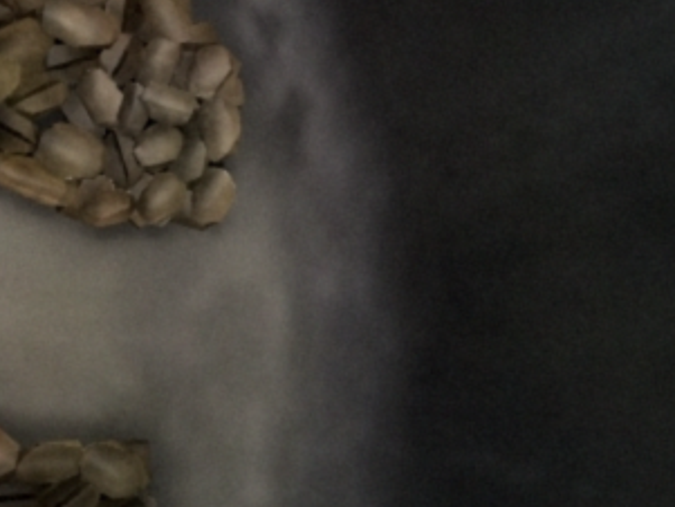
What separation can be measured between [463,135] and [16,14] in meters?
0.07

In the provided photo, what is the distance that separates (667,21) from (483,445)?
0.06 meters

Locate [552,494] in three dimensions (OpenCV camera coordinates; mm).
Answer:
(26, 30, 92)

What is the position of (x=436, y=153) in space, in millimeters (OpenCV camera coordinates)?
(14, -15, 116)

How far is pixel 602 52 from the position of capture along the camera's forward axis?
0.294 feet

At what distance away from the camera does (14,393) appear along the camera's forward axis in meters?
0.11

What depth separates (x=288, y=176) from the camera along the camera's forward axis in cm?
13.5

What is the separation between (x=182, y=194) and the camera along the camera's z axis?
0.13 metres

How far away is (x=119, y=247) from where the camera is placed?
0.410ft

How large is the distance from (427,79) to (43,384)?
0.255ft

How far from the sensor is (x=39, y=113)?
0.379 ft

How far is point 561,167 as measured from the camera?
9.6 cm

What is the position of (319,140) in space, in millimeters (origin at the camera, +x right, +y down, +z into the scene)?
(-4, -20, 132)

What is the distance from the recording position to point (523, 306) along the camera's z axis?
4.01 inches

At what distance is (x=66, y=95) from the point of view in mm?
119

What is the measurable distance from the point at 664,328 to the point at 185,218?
0.08m

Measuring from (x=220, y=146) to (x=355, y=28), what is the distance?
0.03 metres

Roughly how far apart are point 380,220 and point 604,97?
0.149 ft
